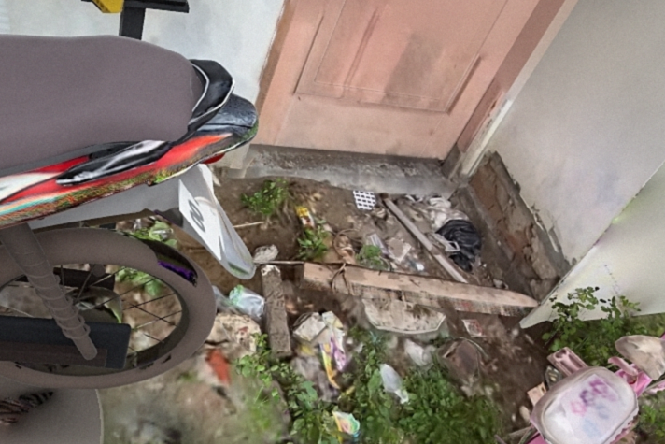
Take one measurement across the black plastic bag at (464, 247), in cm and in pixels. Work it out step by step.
Actual span ≈ 19.6 cm
Edges: (449, 219), (474, 264)
Span in pixels = √((474 − 449)² + (264 − 219)²) = 51 px
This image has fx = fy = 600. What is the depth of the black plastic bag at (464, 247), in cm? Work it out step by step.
Depth = focal length × actual span ÷ span in pixels = 600 × 19.6 ÷ 51 = 230.6 cm
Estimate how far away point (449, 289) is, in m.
1.947
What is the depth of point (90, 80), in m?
0.826
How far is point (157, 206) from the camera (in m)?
1.003
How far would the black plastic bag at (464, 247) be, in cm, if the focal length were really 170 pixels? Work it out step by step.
Depth = focal length × actual span ÷ span in pixels = 170 × 19.6 ÷ 51 = 65.3 cm
